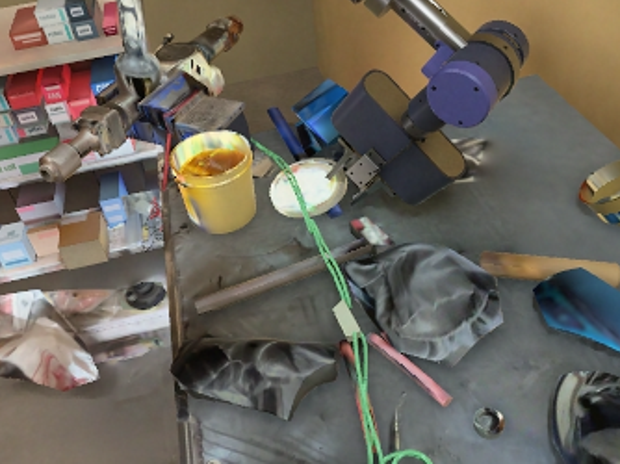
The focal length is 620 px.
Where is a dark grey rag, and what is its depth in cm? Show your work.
Pixel: (221, 379)
Edge pixels: (168, 369), (326, 383)
Span in pixels = sqrt((326 - 168)^2 + (383 - 369)^2) = 159 px
Real span ≈ 17.1 cm
Depth = focal length * real span / span in pixels = 620 * 17.1 / 159 = 66.7 cm
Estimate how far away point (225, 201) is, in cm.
80.8
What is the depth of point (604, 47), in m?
0.94
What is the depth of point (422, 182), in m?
0.73
